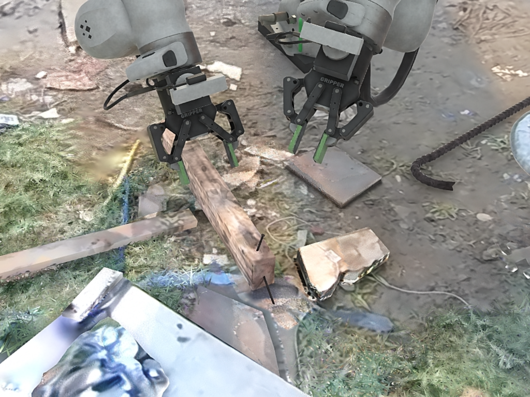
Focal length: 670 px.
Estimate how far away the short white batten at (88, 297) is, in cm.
91.4
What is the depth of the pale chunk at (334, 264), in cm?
108.6
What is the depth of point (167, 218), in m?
1.07
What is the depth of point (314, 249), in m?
1.03
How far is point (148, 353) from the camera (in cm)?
83.6
